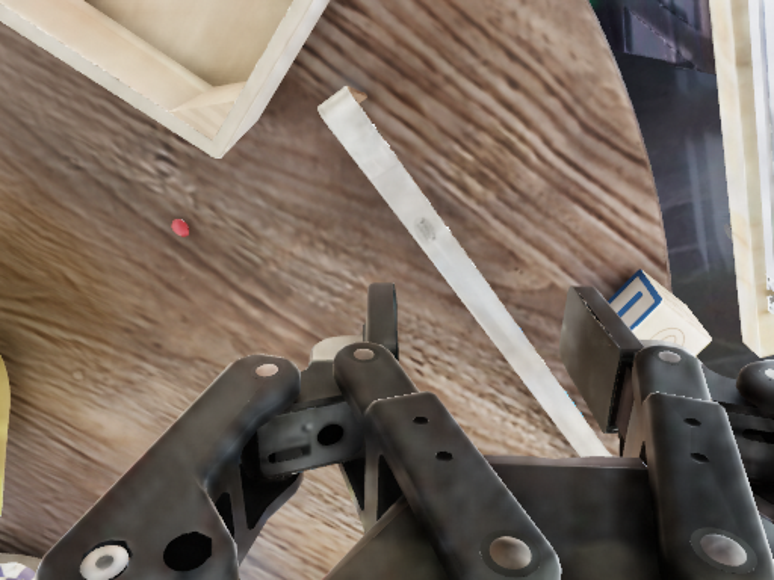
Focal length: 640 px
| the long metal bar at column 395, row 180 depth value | 0.223 m. |
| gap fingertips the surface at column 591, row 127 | 0.122 m. |
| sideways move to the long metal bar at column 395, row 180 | Left by 0.021 m. |
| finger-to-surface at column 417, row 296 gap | 0.112 m. |
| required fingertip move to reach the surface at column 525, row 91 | Right by 0.031 m; up by 0.046 m; forward by 0.102 m. |
